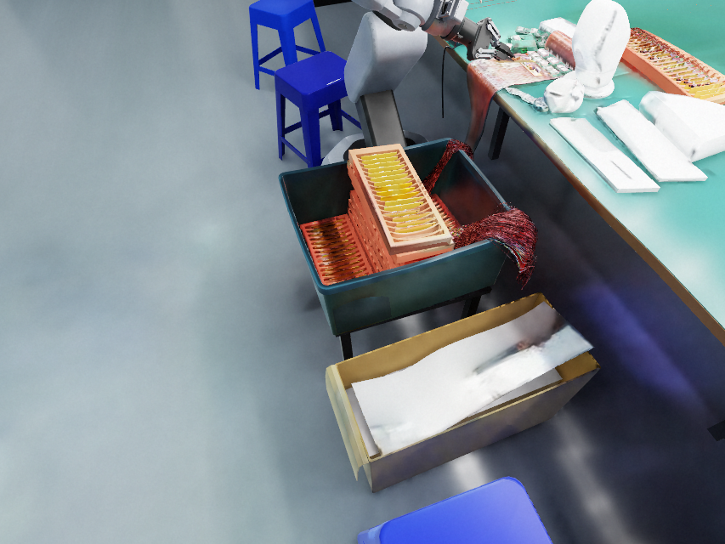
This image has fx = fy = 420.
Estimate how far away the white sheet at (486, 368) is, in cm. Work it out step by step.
Real size ≈ 60.5 cm
Edges: (366, 420), (577, 330)
Apparent size = √((577 - 366)² + (420 - 330)²) = 229 px
Distance from the camera = focal length × real size / apparent size = 420 × 60.5 / 229 = 111.0 cm
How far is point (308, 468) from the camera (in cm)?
126.9
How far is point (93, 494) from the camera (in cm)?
124.7
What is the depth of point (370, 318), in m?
1.104
